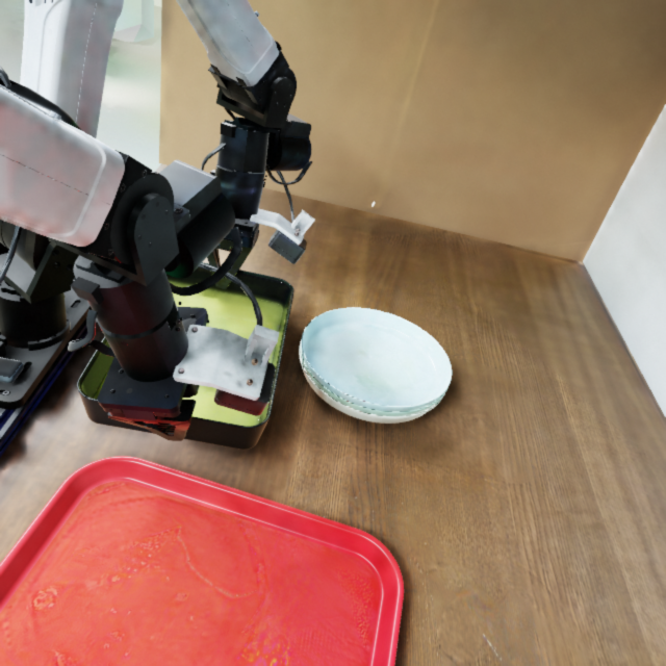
Which is at a greater distance from the camera, the spot at (x=443, y=139) or the white plate at (x=379, y=417)?
=> spot at (x=443, y=139)
Estimate the distance from the camera to the spot at (x=516, y=369). Report lengths in millimetres. Digits only.
=> 781
Hey, which is nearer the camera, the light blue plate at (x=342, y=350) or the spot at (x=513, y=61)?
=> light blue plate at (x=342, y=350)
If you measured straight from the spot at (x=92, y=612) to the white plate at (x=379, y=417) with a ruler, what would you get, in millimetres? Digits only.
=> 323
Could you figure out which of the spot at (x=318, y=117) and the spot at (x=40, y=352) is farther away?
=> spot at (x=318, y=117)
Does the camera see the spot at (x=92, y=612) at a greater distance than the spot at (x=643, y=22)? (Y/N)
=> N
The light blue plate at (x=342, y=350) is how far from the spot at (x=318, y=117), in millimetres? Digits only.
=> 484
